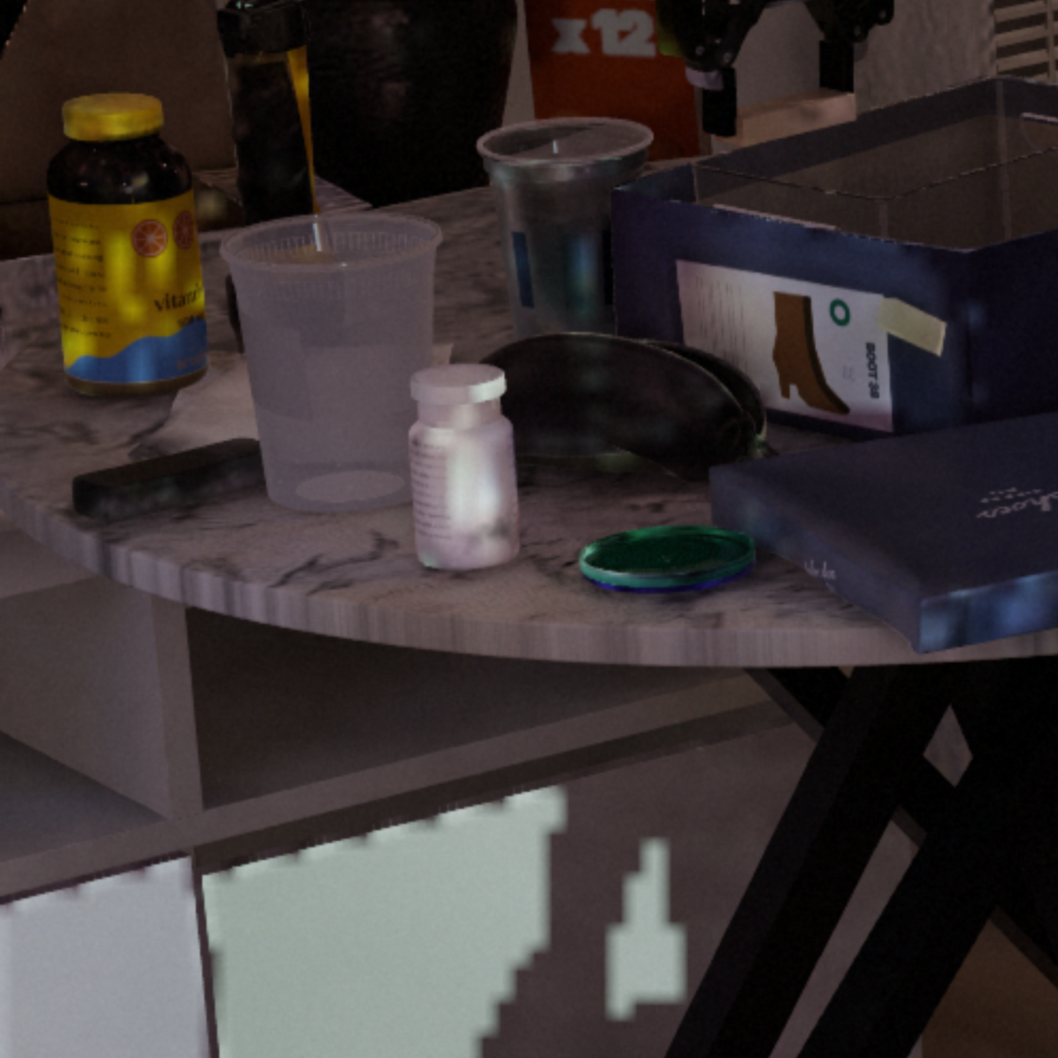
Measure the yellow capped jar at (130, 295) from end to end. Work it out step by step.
True size ~ 14.3 cm
Edges: (115, 141), (140, 395)
Size in the image = sqrt((140 - 115)**2 + (395 - 141)**2) = 255 px
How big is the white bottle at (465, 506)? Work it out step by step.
True size ~ 8.5 cm
Edges: (458, 404), (470, 570)
Size in the image = sqrt((470 - 458)**2 + (570 - 404)**2) = 166 px
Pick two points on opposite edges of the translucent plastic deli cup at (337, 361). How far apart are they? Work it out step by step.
True size ~ 9.6 cm
Edges: (246, 361), (432, 361)
Size in the image = 432 - 246 = 186 px
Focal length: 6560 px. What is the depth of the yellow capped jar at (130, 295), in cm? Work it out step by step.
Depth = focal length * true size / size in the image = 6560 * 14.3 / 255 = 367.9 cm
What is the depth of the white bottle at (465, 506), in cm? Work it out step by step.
Depth = focal length * true size / size in the image = 6560 * 8.5 / 166 = 335.9 cm
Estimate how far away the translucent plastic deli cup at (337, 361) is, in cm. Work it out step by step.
Depth = focal length * true size / size in the image = 6560 * 9.6 / 186 = 338.6 cm
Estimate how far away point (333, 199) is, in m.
4.13
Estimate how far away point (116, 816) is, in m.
4.04
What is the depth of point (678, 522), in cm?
338.5
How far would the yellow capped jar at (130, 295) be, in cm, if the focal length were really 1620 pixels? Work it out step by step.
Depth = focal length * true size / size in the image = 1620 * 14.3 / 255 = 90.8 cm
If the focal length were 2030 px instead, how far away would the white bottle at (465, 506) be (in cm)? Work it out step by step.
Depth = focal length * true size / size in the image = 2030 * 8.5 / 166 = 103.9 cm
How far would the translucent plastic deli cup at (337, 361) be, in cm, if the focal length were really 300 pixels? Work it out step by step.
Depth = focal length * true size / size in the image = 300 * 9.6 / 186 = 15.5 cm
